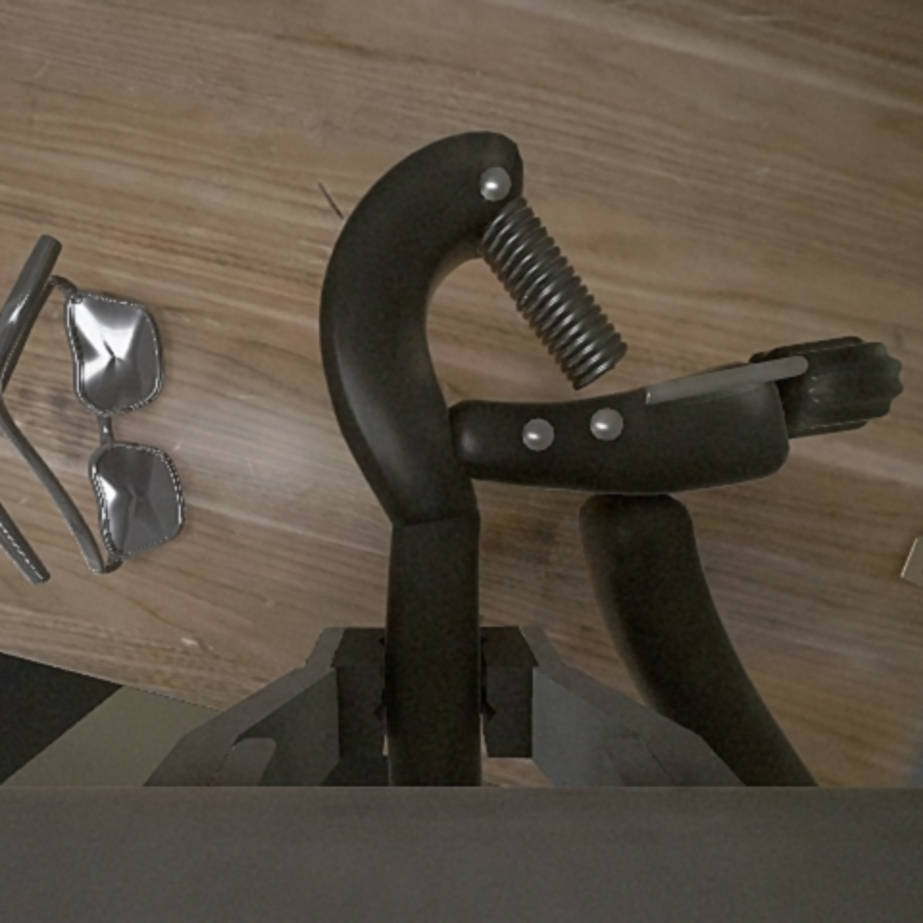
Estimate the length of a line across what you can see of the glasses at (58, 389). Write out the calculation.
Actual size ~ 12.5 cm
Edges: (38, 240), (81, 551)
Size in the image = sqrt((81 - 38)**2 + (551 - 240)**2) = 314 px
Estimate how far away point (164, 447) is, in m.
0.192
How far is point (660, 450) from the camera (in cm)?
6.4
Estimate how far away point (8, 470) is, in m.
0.194
